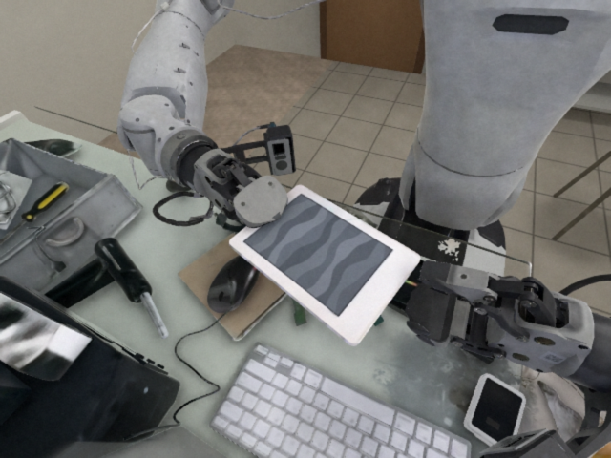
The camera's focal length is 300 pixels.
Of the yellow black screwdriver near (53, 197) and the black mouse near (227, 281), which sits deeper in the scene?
The yellow black screwdriver.
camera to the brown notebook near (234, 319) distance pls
445 millimetres.
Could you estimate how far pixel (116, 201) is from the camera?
564 millimetres.
